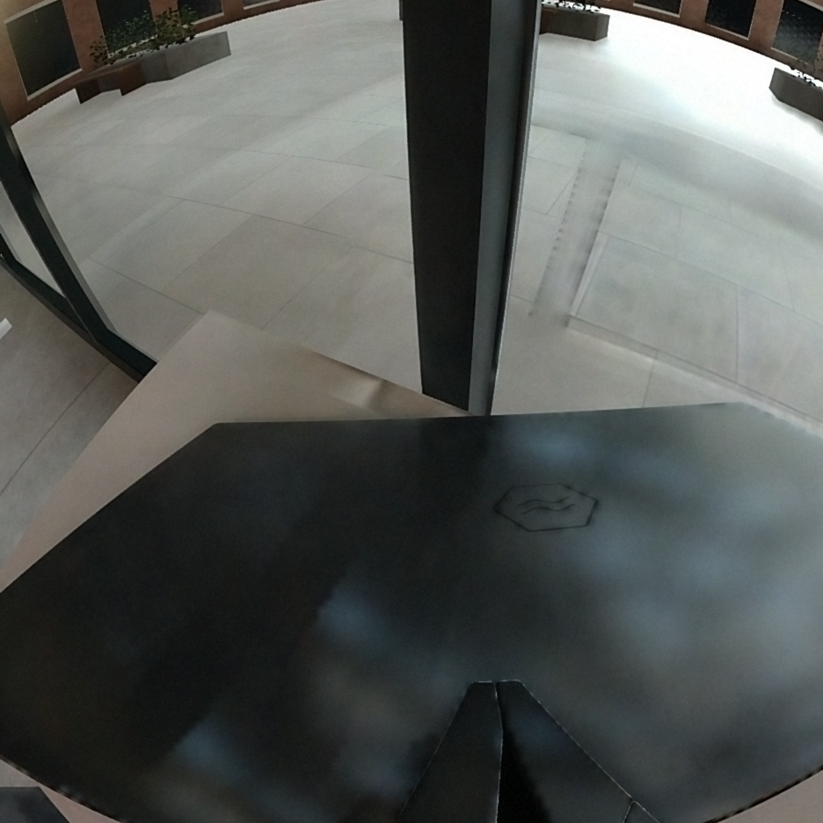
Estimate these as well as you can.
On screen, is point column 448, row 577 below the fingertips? no
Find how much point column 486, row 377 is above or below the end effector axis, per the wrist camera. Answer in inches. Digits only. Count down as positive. -0.9
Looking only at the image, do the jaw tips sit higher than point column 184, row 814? yes
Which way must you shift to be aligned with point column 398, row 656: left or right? left
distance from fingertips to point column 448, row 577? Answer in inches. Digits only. 2.2
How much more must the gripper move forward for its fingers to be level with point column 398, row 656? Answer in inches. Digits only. 0.9
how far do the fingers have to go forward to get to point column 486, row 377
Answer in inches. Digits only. 14.9
